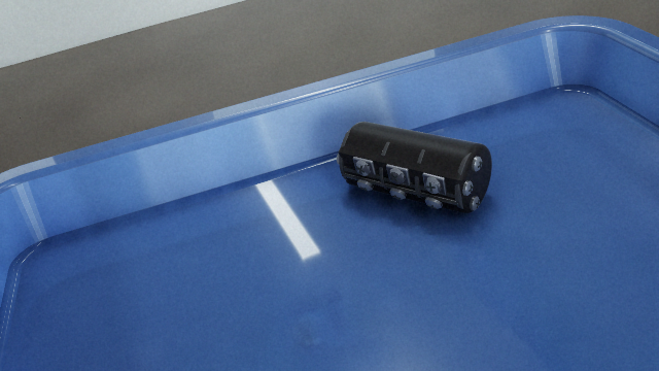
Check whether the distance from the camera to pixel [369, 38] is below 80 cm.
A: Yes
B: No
A

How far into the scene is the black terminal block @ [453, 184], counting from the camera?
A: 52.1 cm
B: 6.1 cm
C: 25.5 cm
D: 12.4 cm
C

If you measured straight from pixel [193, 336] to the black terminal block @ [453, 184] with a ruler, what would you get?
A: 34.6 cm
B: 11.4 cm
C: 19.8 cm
B

